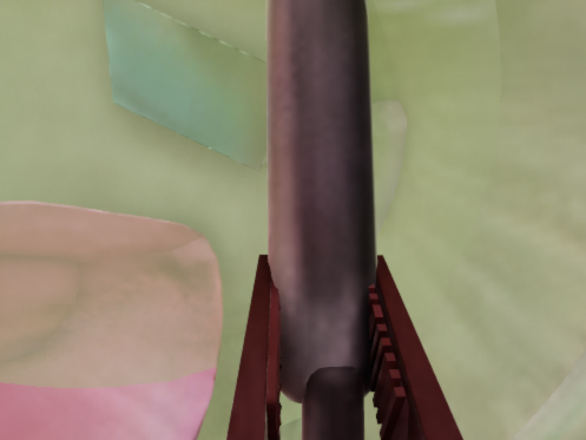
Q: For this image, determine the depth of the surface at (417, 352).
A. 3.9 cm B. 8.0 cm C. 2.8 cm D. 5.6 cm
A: B
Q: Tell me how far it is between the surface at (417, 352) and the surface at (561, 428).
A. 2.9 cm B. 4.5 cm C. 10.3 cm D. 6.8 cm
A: D
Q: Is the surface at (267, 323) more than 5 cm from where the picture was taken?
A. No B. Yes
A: B
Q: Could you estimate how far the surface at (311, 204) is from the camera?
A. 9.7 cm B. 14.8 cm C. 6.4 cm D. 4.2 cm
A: A
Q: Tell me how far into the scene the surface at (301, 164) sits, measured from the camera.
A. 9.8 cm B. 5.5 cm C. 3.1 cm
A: A
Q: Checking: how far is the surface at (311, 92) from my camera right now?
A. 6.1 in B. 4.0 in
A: B
